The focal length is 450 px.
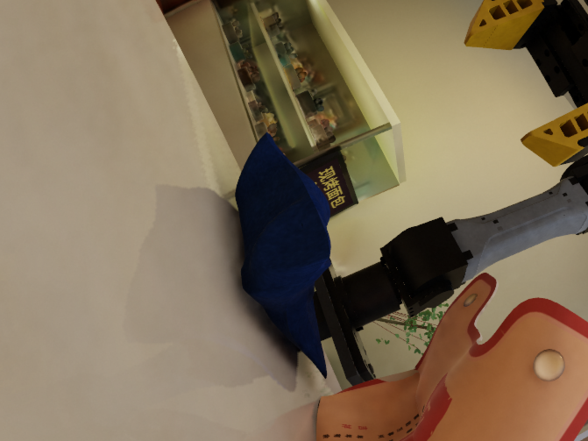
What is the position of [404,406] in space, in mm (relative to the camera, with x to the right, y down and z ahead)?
(63, 109, 245)

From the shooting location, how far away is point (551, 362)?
0.131 meters

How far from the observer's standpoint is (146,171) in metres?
0.170

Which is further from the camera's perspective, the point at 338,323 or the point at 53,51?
the point at 338,323

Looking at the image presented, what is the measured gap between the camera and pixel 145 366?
11.1 centimetres

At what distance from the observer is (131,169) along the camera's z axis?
0.156 m

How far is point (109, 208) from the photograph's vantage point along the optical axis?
12.9cm

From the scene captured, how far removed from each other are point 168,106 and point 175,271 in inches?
4.45

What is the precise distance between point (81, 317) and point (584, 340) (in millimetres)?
154

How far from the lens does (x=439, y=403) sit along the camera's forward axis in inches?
6.66

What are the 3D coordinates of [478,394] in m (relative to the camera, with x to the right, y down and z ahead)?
(0.067, 0.064, 0.148)

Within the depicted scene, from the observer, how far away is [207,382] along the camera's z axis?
0.141 m

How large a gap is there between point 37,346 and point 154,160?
0.119 metres

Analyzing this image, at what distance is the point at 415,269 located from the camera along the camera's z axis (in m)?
0.473

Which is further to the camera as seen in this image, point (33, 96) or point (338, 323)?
point (338, 323)

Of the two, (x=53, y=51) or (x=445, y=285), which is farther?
(x=445, y=285)

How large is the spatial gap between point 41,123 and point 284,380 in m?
0.174

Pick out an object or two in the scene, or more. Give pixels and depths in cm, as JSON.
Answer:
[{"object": "blue cloth", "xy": [296, 238], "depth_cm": 20.4}]
